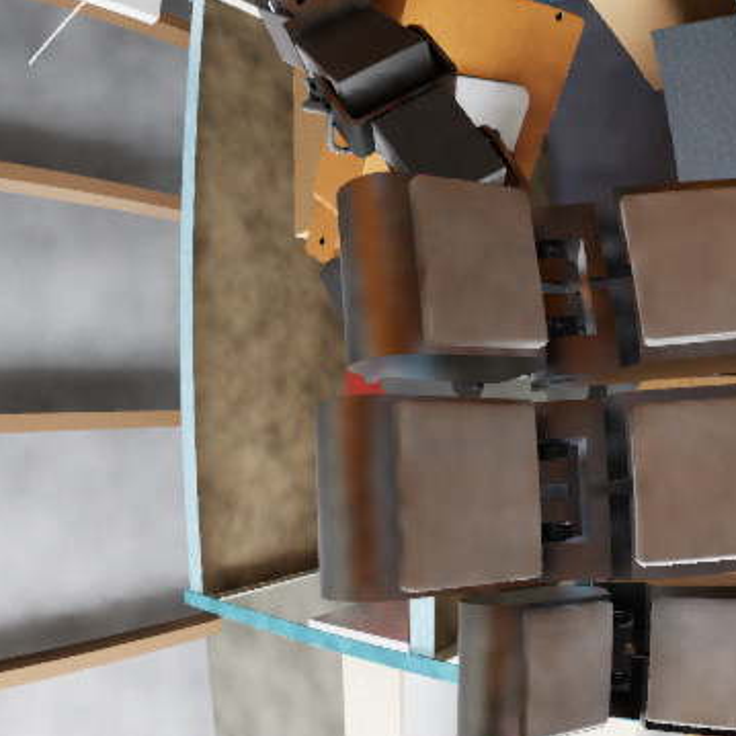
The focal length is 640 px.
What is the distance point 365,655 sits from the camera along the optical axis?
2.589ft

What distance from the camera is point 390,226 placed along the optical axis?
9.3 cm

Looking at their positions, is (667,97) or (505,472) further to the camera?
(667,97)

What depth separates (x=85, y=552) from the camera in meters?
1.75

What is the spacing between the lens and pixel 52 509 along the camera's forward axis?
1681 millimetres

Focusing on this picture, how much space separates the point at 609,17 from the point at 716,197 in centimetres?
85.1

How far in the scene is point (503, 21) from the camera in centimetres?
26.2

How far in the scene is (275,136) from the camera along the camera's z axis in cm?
129.0

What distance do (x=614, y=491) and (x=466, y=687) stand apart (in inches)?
1.83

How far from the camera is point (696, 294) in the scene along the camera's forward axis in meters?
0.10

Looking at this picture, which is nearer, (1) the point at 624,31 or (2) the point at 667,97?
(2) the point at 667,97

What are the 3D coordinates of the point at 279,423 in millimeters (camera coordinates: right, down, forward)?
(-172, 108, 1246)

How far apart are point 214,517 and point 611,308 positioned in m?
1.08

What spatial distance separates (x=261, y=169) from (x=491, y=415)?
1.25 meters

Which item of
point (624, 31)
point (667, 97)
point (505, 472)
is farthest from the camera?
point (624, 31)

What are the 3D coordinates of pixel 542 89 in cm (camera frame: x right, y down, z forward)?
(9.0, -14.5, 30.4)

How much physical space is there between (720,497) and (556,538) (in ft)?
0.10

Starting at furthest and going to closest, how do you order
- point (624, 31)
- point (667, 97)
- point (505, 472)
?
point (624, 31) > point (667, 97) > point (505, 472)

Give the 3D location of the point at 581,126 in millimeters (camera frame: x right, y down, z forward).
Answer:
(413, -475, 1150)

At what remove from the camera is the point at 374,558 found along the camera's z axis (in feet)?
0.28

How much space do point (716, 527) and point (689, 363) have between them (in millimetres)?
28

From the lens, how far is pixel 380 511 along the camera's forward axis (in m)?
0.09
